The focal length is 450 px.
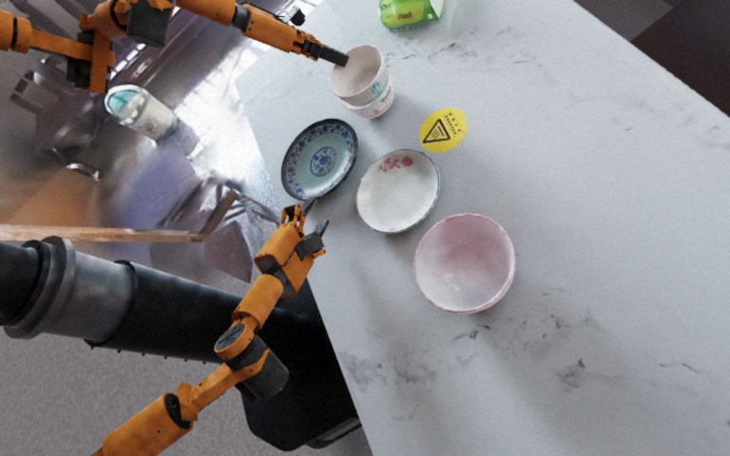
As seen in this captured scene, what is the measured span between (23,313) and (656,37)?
1.35 m

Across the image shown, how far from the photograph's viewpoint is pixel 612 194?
66.1 cm

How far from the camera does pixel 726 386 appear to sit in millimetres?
525

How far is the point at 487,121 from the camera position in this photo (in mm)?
812

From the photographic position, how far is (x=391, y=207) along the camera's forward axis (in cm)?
84.5

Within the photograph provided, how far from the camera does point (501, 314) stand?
2.235 feet

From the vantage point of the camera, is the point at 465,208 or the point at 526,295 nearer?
the point at 526,295

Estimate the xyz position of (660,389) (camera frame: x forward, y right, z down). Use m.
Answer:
(0.554, 0.366, 0.201)

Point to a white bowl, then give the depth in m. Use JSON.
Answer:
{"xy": [359, 85], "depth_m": 0.886}

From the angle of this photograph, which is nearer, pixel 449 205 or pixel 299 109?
pixel 449 205

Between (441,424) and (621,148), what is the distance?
0.50m

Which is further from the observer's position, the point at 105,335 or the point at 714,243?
the point at 105,335

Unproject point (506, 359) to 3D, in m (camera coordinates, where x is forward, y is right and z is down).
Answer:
(0.656, 0.207, 0.193)

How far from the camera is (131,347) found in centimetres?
79.8

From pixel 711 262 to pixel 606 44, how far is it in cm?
39.4

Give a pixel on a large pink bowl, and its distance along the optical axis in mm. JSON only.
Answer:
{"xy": [459, 282], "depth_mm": 720}

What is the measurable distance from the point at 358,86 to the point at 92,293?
23.44 inches

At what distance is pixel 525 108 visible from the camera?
0.78m

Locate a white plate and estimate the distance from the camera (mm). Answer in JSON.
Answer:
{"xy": [380, 196], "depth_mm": 867}

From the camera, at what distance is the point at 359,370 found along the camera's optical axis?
2.519ft
